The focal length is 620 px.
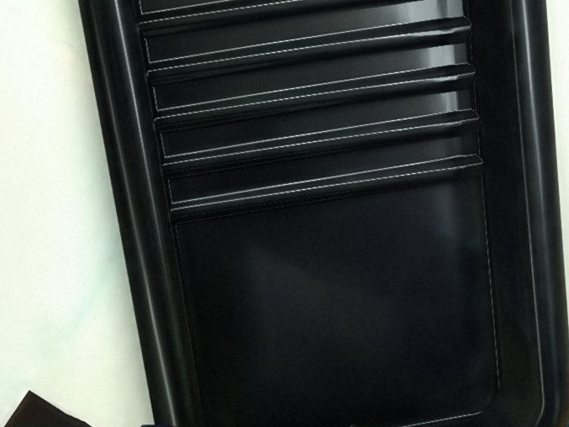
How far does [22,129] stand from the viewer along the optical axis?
0.726 feet

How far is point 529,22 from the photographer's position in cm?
20.9

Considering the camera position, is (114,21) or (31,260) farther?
(31,260)

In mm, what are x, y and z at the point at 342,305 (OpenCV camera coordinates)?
(23, 36, 246)

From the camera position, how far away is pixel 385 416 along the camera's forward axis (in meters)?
0.256

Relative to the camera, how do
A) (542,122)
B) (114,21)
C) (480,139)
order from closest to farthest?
1. (114,21)
2. (542,122)
3. (480,139)

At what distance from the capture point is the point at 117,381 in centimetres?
24.1

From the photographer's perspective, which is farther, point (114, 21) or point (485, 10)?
point (485, 10)

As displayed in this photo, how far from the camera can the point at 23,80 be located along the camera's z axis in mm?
219

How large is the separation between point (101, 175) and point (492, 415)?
0.182m

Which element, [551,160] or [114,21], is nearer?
[114,21]

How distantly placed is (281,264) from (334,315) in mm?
30

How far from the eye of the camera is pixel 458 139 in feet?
0.795

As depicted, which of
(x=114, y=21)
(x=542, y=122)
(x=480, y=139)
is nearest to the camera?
(x=114, y=21)

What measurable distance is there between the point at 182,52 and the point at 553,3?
0.466 feet

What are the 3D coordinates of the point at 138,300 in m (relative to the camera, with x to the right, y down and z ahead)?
(-0.050, 0.030, 0.208)

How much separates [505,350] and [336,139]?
0.357ft

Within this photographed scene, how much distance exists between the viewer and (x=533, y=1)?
0.684ft

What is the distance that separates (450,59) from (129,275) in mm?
143

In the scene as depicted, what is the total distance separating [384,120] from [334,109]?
0.020m

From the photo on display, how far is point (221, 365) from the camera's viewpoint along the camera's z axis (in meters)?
0.244

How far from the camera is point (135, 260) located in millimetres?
205

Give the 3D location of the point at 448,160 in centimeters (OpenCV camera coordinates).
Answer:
(6.3, -2.1, 24.2)
